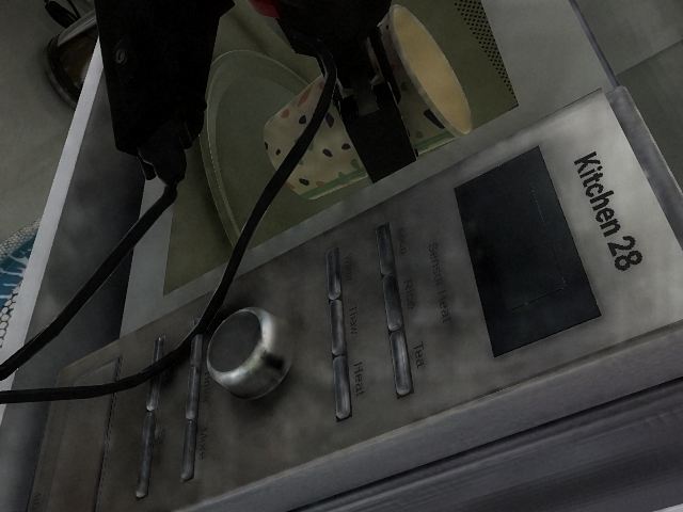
Prompt: What depth does the camera see pixel x=524, y=243 at?
Response: 205 mm

Prompt: What depth does the camera see pixel x=111, y=508 at?
Response: 250 mm

Prompt: What depth does the camera see pixel x=582, y=377 at?
Response: 184 mm

Prompt: What depth does the camera see pixel x=582, y=95 at?
Response: 264 mm

Prompt: What depth does the camera see pixel x=384, y=236 at?
Response: 239 mm

Prompt: What depth does the camera see pixel x=141, y=474 at?
Response: 247 mm

Prompt: What's the distance from my viewpoint to pixel x=187, y=114?
Response: 284 mm

